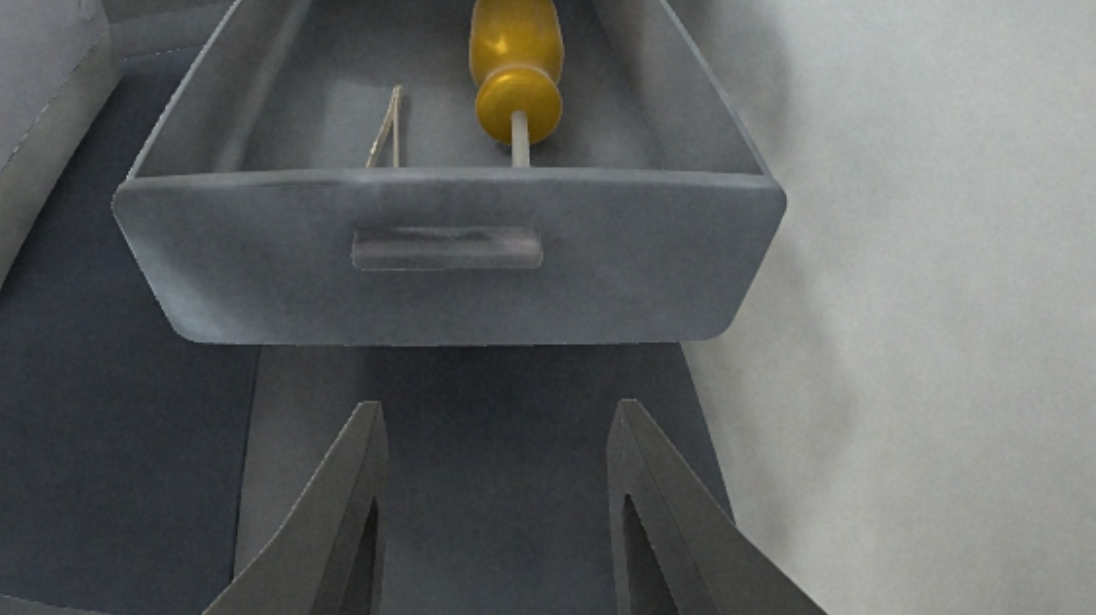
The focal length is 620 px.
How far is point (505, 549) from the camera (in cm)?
14.8
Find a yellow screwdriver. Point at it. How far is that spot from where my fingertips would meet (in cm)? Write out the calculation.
Where the fingertips would meet: pixel (499, 423), depth ≈ 10.2 cm
Yellow screwdriver: pixel (518, 117), depth ≈ 14.8 cm
Forward = object depth - fingertip depth = 14.8 - 10.2 = 4.6 cm
Right of the fingertips ≈ 0.7 cm
Down from the fingertips ≈ -6.4 cm
Distance = √(forward² + right² + down²) = √(4.6² + 0.7² + (-6.4)²) = 7.9 cm
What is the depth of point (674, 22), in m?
0.141
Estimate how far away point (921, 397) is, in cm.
10.0
